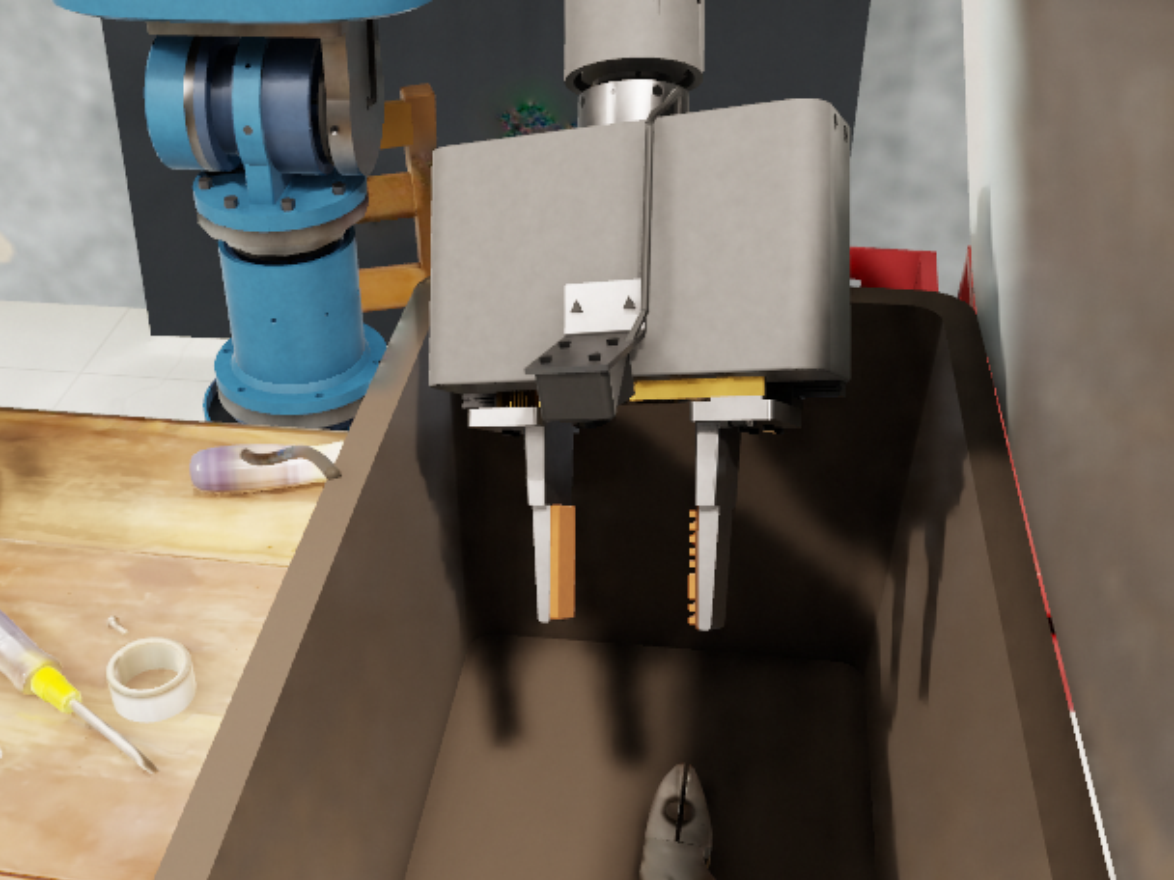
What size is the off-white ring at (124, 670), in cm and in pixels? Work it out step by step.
Real size ~ 3.8 cm
Edge pixels: (110, 688), (192, 671)
Size in the image = sqrt((192 - 110)**2 + (688 - 671)**2) = 84 px
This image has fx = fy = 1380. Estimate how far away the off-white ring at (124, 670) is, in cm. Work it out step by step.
Depth = focal length * real size / size in the image = 1380 * 3.8 / 84 = 62.4 cm
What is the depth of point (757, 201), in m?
0.422
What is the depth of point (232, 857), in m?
0.351
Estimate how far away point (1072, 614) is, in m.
0.350
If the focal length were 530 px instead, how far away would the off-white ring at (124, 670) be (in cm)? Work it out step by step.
Depth = focal length * real size / size in the image = 530 * 3.8 / 84 = 24.0 cm
